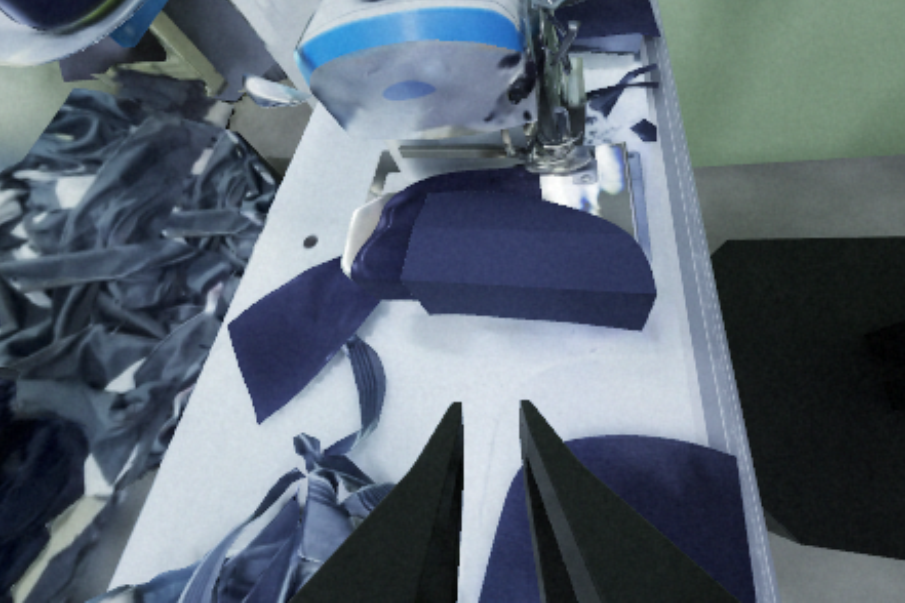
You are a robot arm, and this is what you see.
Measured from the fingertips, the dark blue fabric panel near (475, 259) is one hundred thirty-nine millimetres away.
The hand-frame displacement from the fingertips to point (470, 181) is eight millimetres left, forty-three millimetres up and one hundred ninety-seven millimetres forward.
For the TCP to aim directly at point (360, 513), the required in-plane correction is eighty millimetres left and one hundred forty-seven millimetres down.
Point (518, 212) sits one hundred sixty-four millimetres from the gripper's fingertips.
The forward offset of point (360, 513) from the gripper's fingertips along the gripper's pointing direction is sixty-five millimetres.
